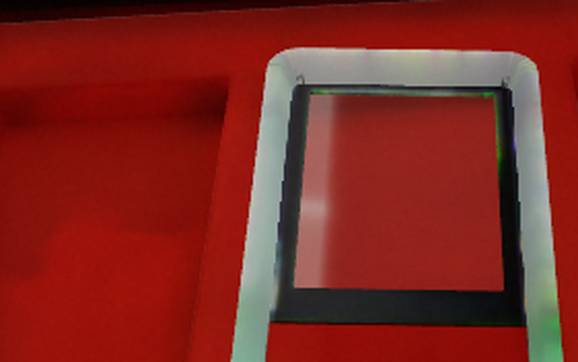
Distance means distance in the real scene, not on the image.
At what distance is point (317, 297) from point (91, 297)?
119 mm

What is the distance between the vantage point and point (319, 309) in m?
0.224

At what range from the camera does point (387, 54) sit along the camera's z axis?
26.7 centimetres

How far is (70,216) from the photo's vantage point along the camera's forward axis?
0.355 meters

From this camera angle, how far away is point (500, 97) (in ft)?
0.841

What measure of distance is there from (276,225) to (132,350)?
92mm

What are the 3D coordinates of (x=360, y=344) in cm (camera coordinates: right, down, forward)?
(1.8, 4.0, 30.7)

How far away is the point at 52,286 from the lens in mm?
335

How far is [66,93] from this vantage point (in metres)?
0.380

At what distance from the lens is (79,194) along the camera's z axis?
1.186 feet

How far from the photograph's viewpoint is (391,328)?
0.310m

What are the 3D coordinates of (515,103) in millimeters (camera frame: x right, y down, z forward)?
(46, -16, 255)

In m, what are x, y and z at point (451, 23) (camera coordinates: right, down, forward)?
(0.049, -0.048, 0.378)

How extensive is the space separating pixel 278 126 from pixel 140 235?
102 millimetres

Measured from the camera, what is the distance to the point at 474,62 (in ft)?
0.864
